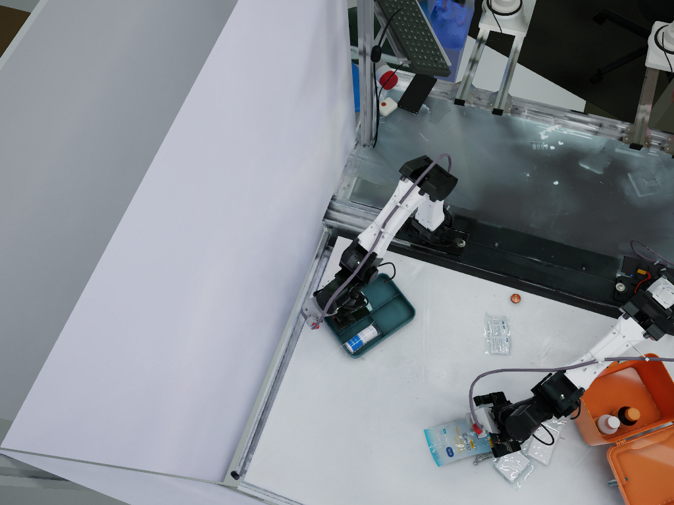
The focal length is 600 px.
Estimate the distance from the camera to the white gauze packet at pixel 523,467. 1.44 m
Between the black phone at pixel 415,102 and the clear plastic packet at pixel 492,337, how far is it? 0.78 m
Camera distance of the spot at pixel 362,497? 1.45 m
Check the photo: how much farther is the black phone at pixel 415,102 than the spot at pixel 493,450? 0.54 m
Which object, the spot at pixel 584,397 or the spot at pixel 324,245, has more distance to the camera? the spot at pixel 324,245
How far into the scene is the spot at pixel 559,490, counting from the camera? 1.43 m
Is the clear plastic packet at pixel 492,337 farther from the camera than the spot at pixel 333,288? yes
